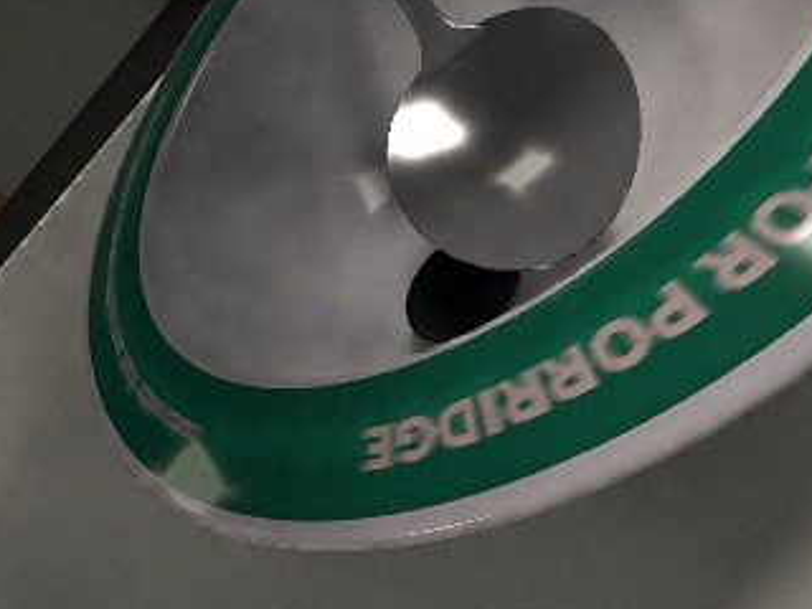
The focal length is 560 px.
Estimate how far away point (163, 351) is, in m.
0.089
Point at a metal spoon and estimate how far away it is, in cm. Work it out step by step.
Location: (475, 171)
Edge pixels: (403, 96), (616, 44)
Size in pixels = √((616 − 403)² + (96 − 44)²) = 219 px
Physical size ≈ 4.1 cm
Distance from the camera = focal length × physical size / size in pixels = 560 × 4.1 / 219 = 10.5 cm
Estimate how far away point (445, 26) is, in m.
0.106
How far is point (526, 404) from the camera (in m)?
0.051
